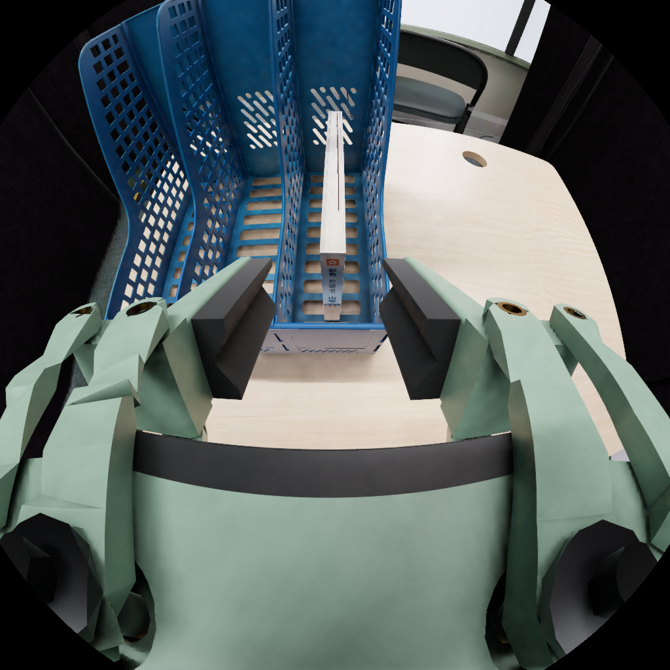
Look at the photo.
Lining the jaws up with the white picture book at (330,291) requires a translation of 0.00 meters to the right and 0.04 meters down.
Relative to the gripper, the spot at (178,243) is on the left.
To be aimed dead at the spot at (301,125), I should move in my camera view up.
The spot at (324,390) is located 0.18 meters from the end effector's fingertips.
Along the gripper's pointing direction, the white picture book lies ahead of the fingertips by 0.10 meters.
The TCP must translate sideways to align with the spot at (301,125), by 0.03 meters to the left.
Along the camera's viewing axis, the spot at (178,243) is 0.30 meters out.
The remaining forward travel before the fingers are even with the spot at (301,125) is 0.25 meters.
